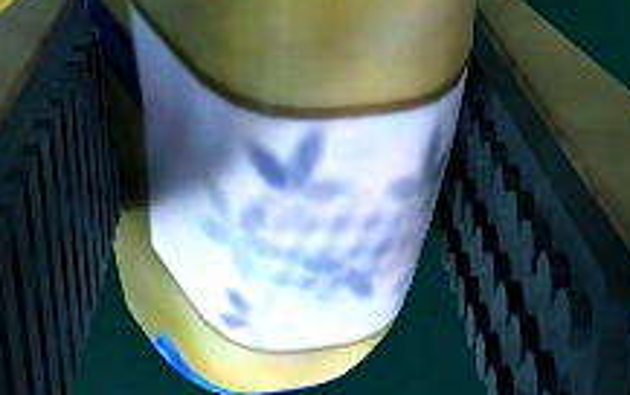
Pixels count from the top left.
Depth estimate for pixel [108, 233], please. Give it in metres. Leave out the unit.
0.095
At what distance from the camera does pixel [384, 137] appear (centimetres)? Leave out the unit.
7.4
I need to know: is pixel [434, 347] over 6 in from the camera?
Yes.
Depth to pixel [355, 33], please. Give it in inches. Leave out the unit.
2.7
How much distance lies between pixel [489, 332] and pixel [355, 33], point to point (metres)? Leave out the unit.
0.022
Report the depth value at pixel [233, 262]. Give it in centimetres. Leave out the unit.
8.2
